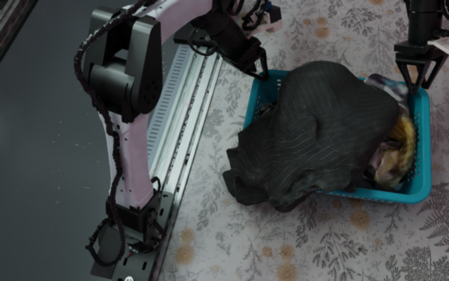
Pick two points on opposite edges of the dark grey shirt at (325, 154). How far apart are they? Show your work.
Real size ≈ 22.1 cm
Endpoints: (261, 115), (360, 176)
Apparent size = sqrt((360 - 261)^2 + (176 - 115)^2) = 116 px
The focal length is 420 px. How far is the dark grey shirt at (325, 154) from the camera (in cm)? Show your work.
Distance from the camera = focal length * real size / apparent size = 420 * 22.1 / 116 = 80.0 cm
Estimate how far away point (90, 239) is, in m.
0.838
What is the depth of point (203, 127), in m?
0.971
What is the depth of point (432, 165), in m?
0.862
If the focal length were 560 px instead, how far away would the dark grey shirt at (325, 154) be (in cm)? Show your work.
Distance from the camera = focal length * real size / apparent size = 560 * 22.1 / 116 = 106.7 cm
